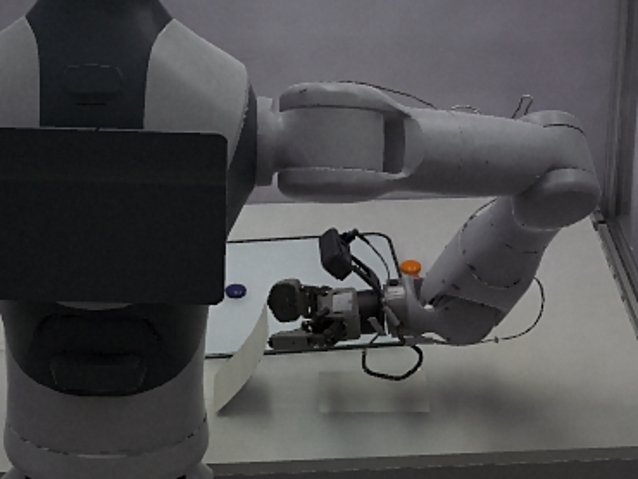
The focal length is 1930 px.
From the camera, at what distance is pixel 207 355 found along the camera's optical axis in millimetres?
2596

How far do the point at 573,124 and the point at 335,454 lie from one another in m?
0.53

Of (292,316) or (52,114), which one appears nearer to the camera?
(52,114)

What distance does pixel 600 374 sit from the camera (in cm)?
257.0

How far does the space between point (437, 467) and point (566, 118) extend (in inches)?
19.97

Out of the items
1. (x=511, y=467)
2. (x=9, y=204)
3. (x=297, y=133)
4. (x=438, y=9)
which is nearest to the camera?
(x=9, y=204)

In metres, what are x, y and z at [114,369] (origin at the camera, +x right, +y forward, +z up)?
(-0.216, 2.042, -0.138)

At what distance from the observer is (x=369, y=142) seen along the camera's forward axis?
202.8 cm

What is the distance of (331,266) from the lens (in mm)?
2374

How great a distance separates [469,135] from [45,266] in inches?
19.43

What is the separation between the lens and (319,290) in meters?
2.48

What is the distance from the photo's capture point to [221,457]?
2.41 m

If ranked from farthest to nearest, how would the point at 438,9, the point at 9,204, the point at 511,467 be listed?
the point at 438,9 → the point at 511,467 → the point at 9,204

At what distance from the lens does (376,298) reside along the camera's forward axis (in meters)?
2.45

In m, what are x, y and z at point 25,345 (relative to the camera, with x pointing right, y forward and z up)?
(-0.314, 2.060, -0.113)

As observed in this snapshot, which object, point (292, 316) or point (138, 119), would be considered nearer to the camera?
point (138, 119)

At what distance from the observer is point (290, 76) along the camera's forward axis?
285.1 centimetres

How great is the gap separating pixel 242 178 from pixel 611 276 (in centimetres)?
92.9

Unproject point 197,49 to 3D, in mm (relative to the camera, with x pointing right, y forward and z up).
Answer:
(-124, 1966, 194)

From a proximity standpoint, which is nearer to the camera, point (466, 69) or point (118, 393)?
point (118, 393)

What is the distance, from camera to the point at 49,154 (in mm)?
1877

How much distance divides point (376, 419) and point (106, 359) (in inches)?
21.34

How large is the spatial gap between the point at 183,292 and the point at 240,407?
620 mm
